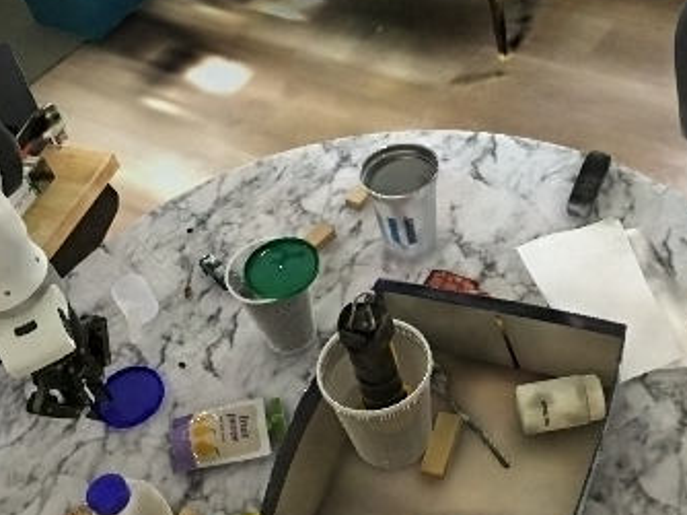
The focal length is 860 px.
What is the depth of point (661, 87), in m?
2.31
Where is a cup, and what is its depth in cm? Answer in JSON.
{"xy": [286, 332], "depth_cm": 100.4}
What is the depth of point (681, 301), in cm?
98.9
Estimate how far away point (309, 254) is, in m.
0.96
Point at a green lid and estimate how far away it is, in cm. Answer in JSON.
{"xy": [295, 266], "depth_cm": 95.6}
